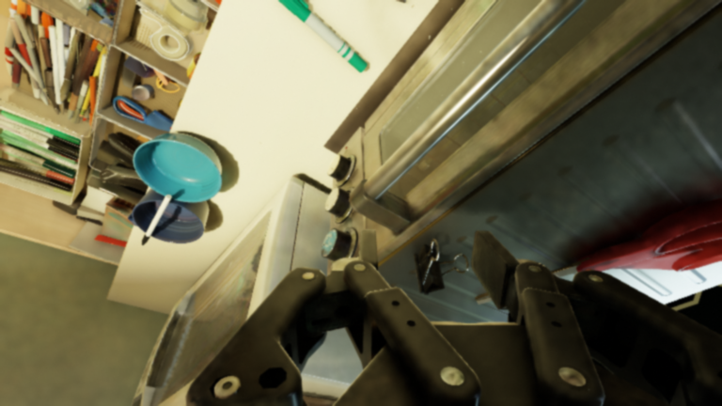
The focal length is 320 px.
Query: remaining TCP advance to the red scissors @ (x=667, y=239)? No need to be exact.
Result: 6 cm
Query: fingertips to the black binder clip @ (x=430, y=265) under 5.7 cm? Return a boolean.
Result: false
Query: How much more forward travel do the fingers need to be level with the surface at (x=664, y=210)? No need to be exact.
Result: 7 cm
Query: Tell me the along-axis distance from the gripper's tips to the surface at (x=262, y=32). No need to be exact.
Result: 27 cm
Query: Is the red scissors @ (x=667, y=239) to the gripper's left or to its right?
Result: right
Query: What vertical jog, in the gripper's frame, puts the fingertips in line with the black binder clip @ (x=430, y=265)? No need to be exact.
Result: 4 cm down
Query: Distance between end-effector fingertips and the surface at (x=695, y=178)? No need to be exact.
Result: 20 cm
